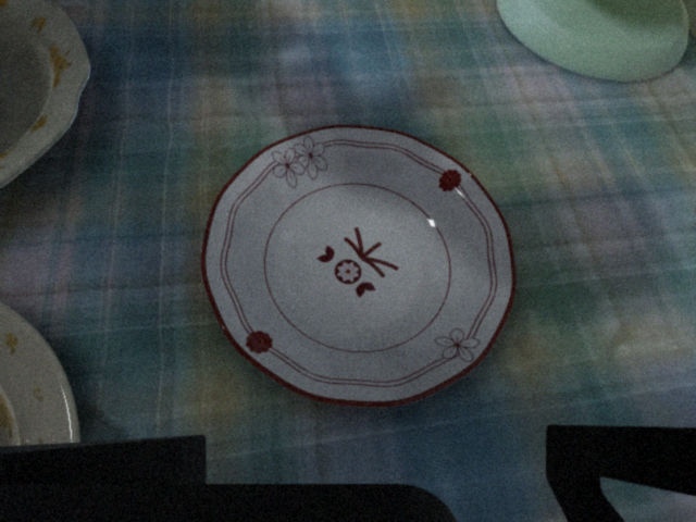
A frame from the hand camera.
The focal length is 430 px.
Along the viewing direction, how far away is the spot at pixel column 445, row 303?
A) 26 cm
B) 47 cm
A
Depth estimate for the spot at pixel column 346, row 282, please.
A) 18 cm
B) 27 cm
B
Estimate the distance between the camera and the spot at pixel column 240, row 273.
A) 36 cm
B) 25 cm
C) 18 cm
B
